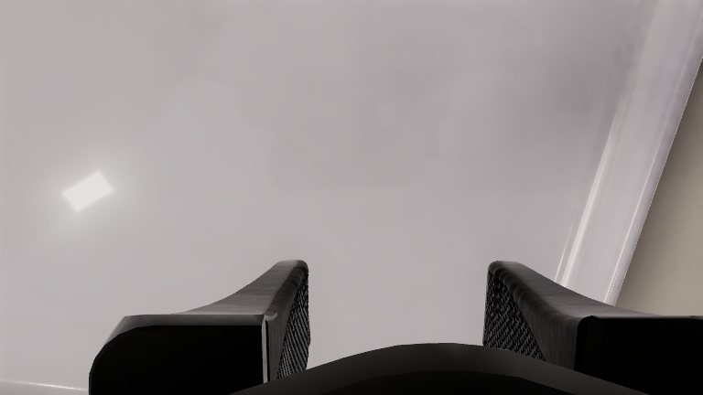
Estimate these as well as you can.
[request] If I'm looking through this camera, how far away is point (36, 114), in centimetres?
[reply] ~22 centimeters
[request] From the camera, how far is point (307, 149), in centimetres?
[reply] ~23 centimeters
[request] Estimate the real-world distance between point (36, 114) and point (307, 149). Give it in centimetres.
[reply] ~7 centimeters
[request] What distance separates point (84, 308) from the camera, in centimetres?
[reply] ~25 centimeters
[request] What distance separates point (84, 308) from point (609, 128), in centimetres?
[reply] ~17 centimeters
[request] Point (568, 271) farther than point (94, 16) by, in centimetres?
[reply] ~4 centimeters
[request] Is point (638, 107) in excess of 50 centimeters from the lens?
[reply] no
